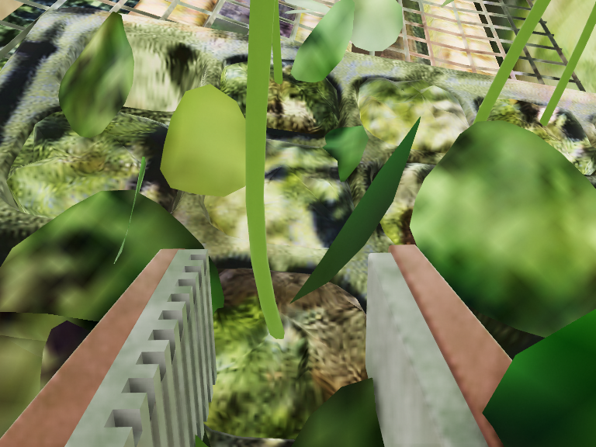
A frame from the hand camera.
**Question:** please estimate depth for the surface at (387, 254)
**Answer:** roughly 7.1 centimeters

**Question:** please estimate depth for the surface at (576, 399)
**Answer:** roughly 3.0 centimeters

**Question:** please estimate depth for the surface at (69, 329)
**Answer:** roughly 7.0 centimeters

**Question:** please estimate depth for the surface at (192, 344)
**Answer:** roughly 6.0 centimeters

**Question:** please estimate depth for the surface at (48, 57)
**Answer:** roughly 14.8 centimeters

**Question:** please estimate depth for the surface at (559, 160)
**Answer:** roughly 11.1 centimeters

